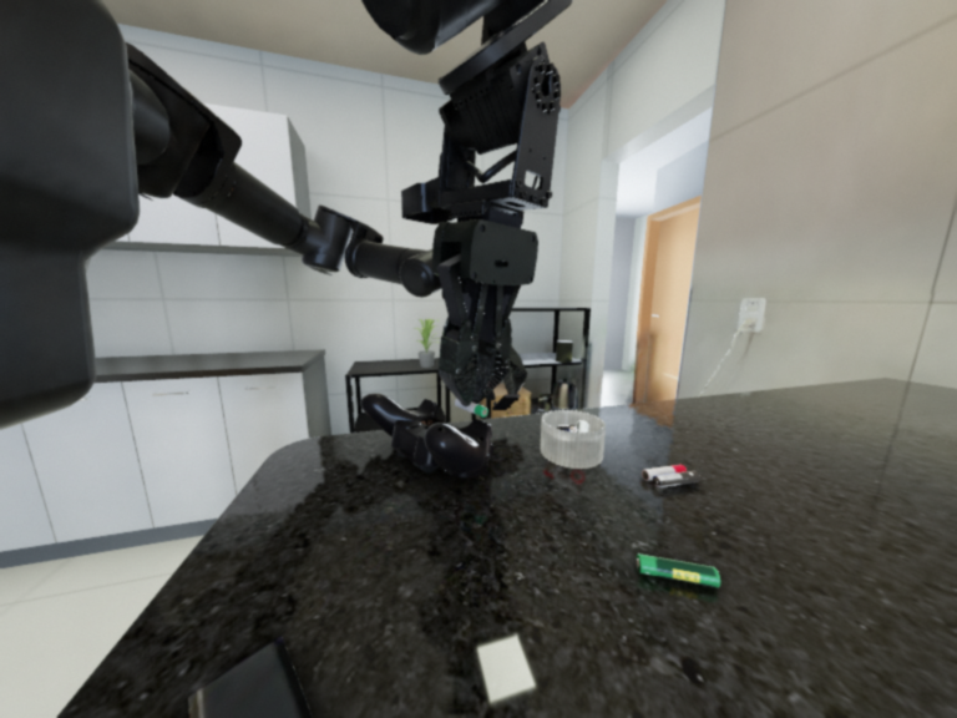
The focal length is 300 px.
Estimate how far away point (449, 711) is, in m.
0.127
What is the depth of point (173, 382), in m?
1.441
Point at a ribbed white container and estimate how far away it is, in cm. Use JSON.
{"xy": [570, 446], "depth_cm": 30.9}
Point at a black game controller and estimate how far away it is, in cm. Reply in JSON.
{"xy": [449, 451], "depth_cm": 24.8}
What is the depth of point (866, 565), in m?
0.199
